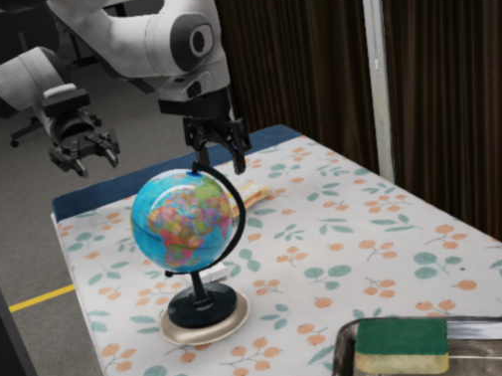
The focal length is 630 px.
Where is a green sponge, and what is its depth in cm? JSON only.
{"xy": [384, 353], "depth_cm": 74.1}
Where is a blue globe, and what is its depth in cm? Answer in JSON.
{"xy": [199, 230], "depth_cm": 79.7}
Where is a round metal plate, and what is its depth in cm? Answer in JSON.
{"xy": [198, 336], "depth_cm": 87.6}
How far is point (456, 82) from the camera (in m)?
1.200
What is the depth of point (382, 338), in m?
0.764
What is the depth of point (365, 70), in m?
1.456
